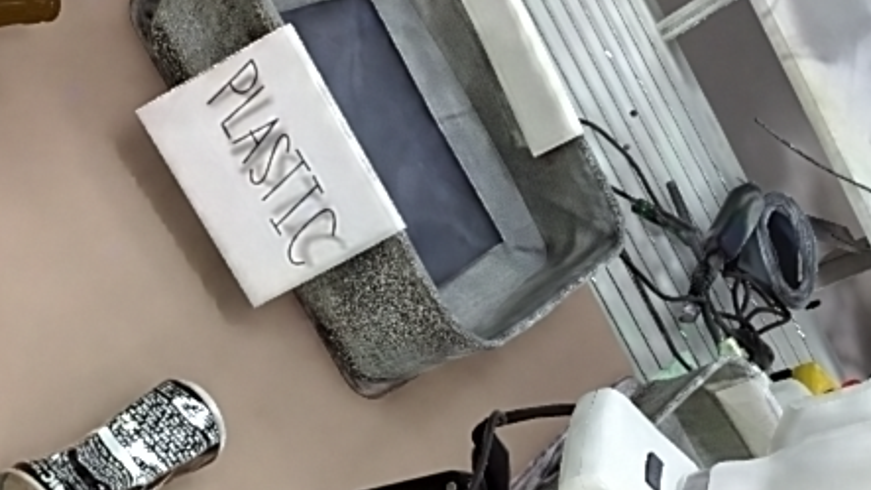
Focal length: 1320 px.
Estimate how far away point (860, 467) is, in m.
0.505
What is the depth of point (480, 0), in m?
0.904
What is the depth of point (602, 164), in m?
1.322
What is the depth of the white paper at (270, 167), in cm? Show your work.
Physical size ≈ 12.6 cm
Endpoints: (213, 67), (328, 269)
Size in the image = sqrt((328 - 213)^2 + (269 - 67)^2) = 232 px
Distance = focal length * physical size / size in the image = 1320 * 12.6 / 232 = 71.7 cm
